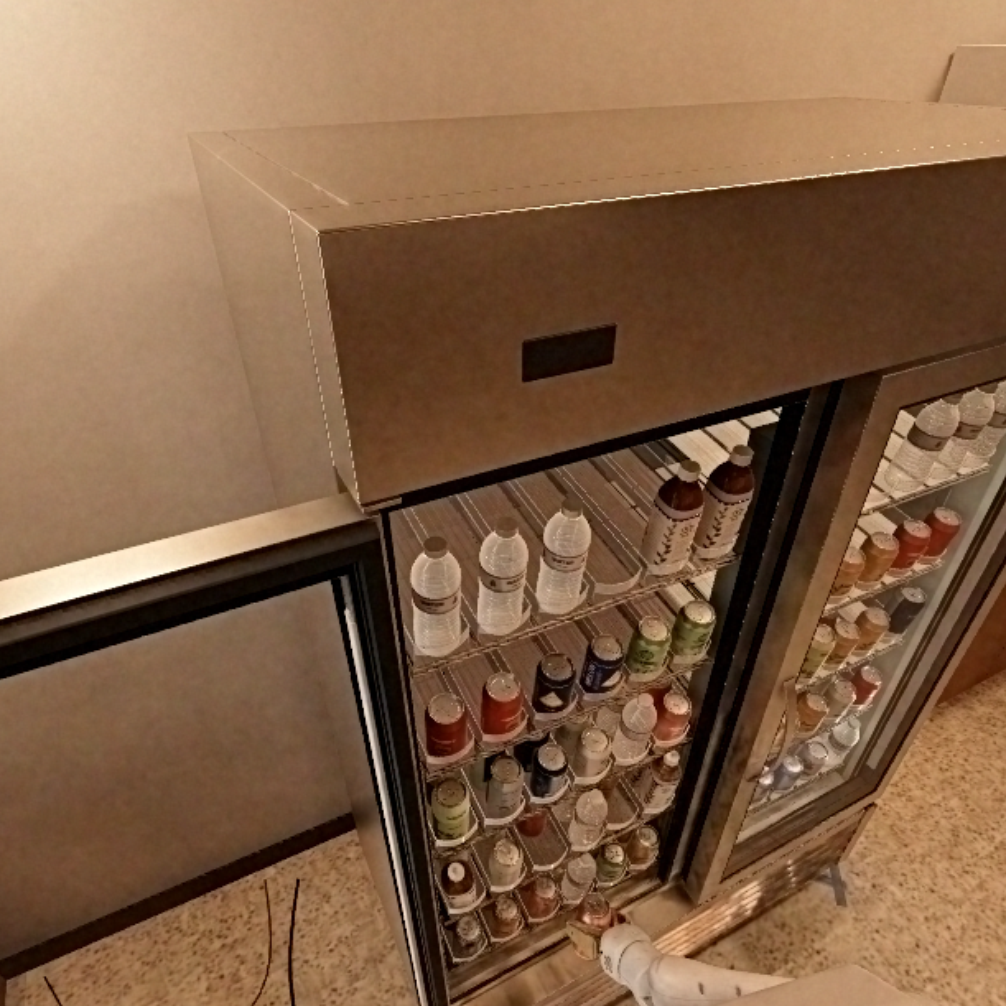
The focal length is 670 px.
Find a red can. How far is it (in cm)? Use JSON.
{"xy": [448, 740], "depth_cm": 103.2}
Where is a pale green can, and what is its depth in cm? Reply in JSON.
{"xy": [455, 825], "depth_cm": 117.3}
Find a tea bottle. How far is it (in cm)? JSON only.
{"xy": [730, 478], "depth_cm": 99.6}
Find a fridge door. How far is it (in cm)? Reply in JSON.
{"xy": [878, 629], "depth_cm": 129.6}
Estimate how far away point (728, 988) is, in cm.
103.2
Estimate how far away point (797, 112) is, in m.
1.18
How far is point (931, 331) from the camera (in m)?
0.85
